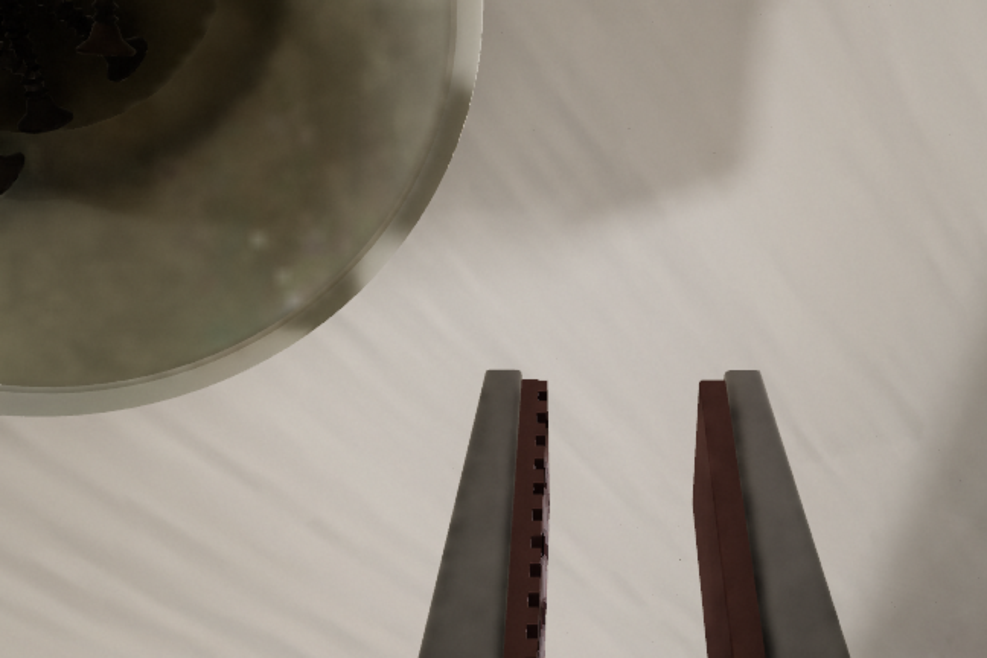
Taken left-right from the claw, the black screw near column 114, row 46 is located 65 mm left.
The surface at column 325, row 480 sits 97 mm from the gripper's fingertips.
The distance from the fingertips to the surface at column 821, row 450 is 150 mm.
